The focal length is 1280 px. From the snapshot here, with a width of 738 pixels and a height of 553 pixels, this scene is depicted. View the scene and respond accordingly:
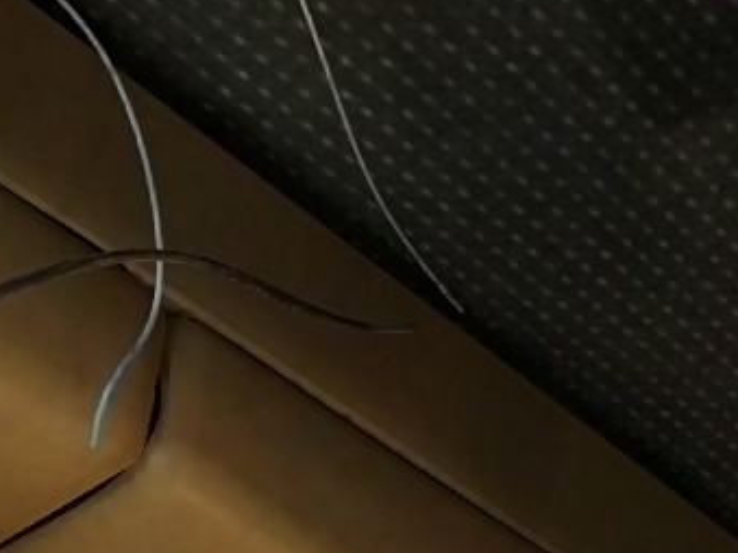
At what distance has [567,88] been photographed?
117.1 cm

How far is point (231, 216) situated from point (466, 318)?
39.3 cm

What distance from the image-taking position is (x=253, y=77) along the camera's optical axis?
3.808 ft

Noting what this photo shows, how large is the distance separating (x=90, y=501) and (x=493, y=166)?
53.5 centimetres

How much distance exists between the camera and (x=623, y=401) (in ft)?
4.815

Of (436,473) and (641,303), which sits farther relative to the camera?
(641,303)

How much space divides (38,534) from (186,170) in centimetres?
31.7

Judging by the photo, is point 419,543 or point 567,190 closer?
point 419,543

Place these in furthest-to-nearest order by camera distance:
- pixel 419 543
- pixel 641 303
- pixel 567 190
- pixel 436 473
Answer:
pixel 641 303
pixel 567 190
pixel 436 473
pixel 419 543

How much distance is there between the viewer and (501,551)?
1096mm

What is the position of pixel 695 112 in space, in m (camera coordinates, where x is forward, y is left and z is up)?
(1.189, -0.291, 0.147)

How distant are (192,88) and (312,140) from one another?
0.405 ft

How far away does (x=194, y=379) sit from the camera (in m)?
0.910

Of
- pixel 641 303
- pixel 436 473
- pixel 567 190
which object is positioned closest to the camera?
pixel 436 473

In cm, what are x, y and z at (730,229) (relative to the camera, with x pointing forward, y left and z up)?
(128.8, -35.0, 4.5)

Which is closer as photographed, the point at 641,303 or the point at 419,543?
the point at 419,543

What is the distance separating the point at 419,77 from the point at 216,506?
1.542 ft

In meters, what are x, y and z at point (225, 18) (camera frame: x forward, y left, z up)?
(1.118, 0.125, 0.224)

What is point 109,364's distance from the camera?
2.778 ft

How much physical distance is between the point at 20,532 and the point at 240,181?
1.162ft

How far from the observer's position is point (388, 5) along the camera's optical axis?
1.111m

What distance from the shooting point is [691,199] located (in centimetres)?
126.1

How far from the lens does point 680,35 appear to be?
1.133 metres
